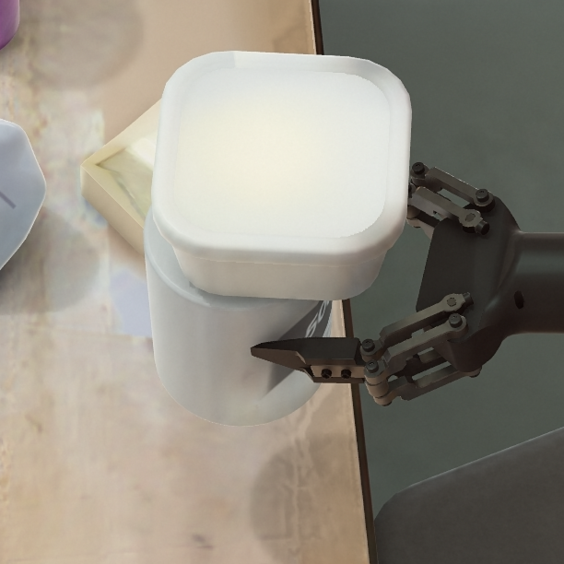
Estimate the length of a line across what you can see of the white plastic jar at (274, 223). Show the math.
Real size ≈ 19.5 cm
Opposite edges: (265, 423), (283, 53)
Size in the image = sqrt((283 - 265)^2 + (423 - 53)^2) = 370 px
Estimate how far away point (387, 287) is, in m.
2.88
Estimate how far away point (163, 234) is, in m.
1.46
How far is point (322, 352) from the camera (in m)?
1.50
